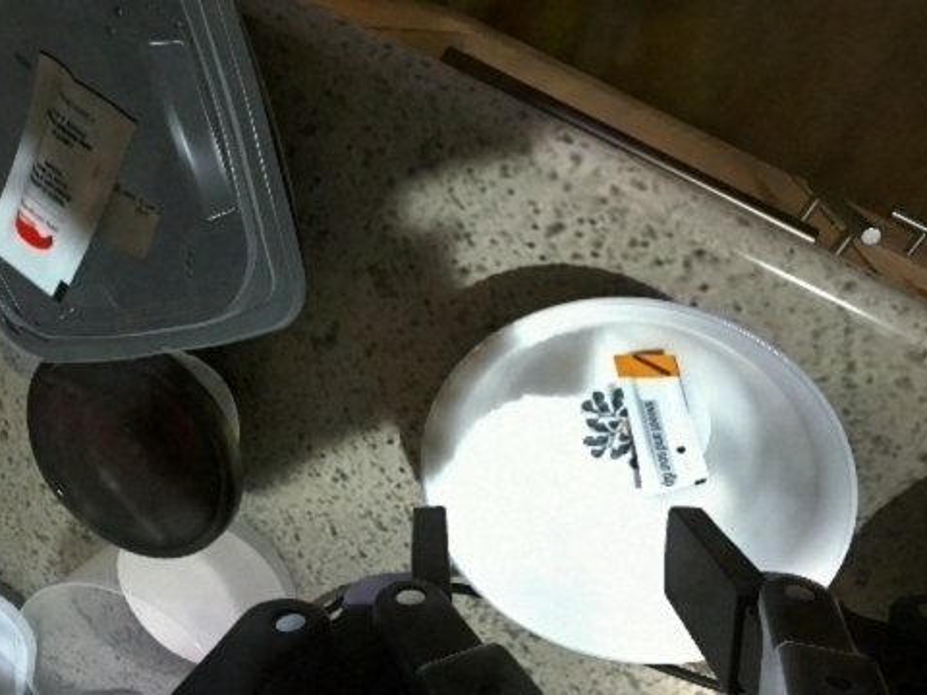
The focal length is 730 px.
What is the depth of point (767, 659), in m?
0.109
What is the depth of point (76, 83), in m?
0.244
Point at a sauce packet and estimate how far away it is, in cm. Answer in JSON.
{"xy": [659, 423], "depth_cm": 29.6}
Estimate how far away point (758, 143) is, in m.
1.035
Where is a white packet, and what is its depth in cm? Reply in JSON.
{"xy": [39, 203], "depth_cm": 26.6}
